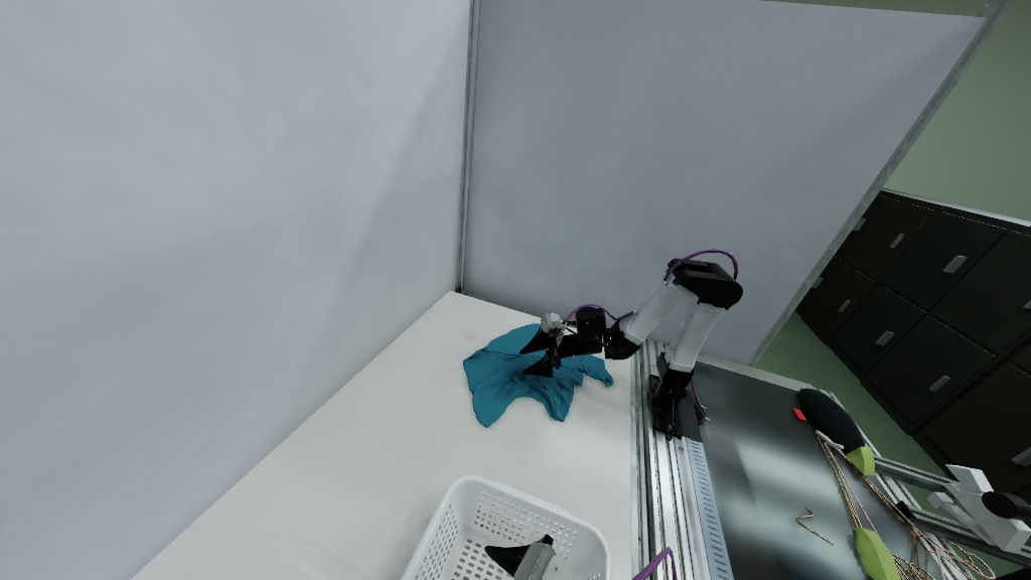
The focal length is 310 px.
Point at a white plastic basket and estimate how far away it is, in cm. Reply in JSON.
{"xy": [467, 494], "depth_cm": 52.0}
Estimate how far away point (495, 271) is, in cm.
120.8
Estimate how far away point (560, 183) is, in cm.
98.9
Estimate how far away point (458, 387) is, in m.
0.814
